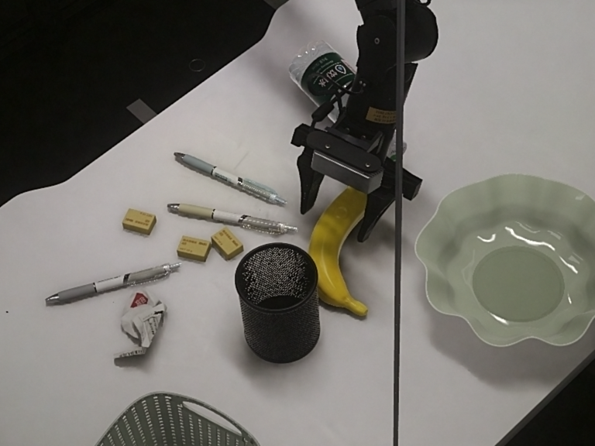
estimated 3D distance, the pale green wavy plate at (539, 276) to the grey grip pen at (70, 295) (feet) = 1.6
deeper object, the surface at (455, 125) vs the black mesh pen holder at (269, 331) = surface at (455, 125)
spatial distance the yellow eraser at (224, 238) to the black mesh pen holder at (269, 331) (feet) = 0.5
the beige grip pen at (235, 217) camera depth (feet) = 4.9
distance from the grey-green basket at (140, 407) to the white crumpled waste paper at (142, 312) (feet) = 0.5
